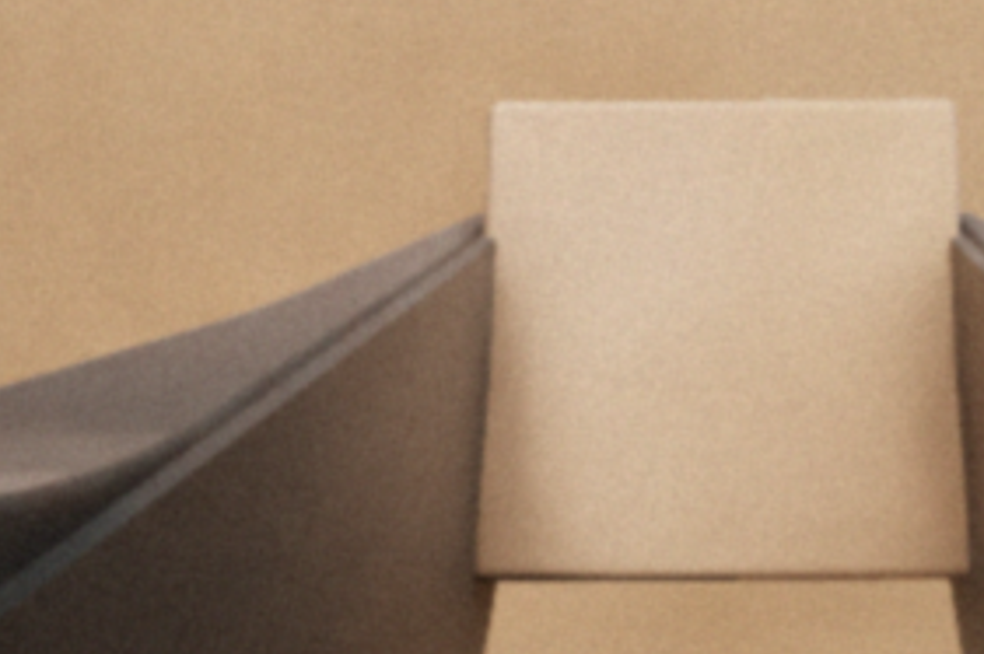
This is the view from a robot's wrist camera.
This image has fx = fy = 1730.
<question>Check whether the width of the small block is under 0.61 in. (yes/no)</question>
<answer>No.</answer>
<question>Estimate how far from the lens the small block is.</question>
<answer>4.0 in.</answer>
